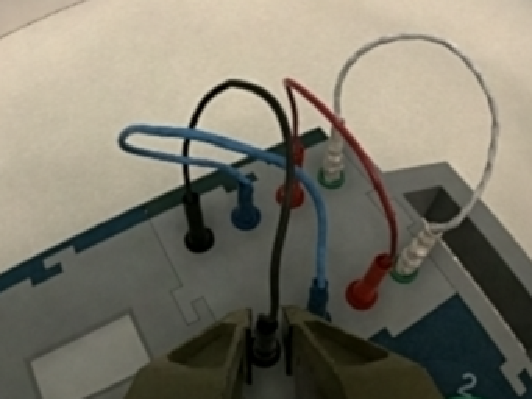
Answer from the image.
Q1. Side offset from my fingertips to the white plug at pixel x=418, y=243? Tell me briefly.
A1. Taken left-right from the claw, the white plug at pixel x=418, y=243 is located 60mm right.

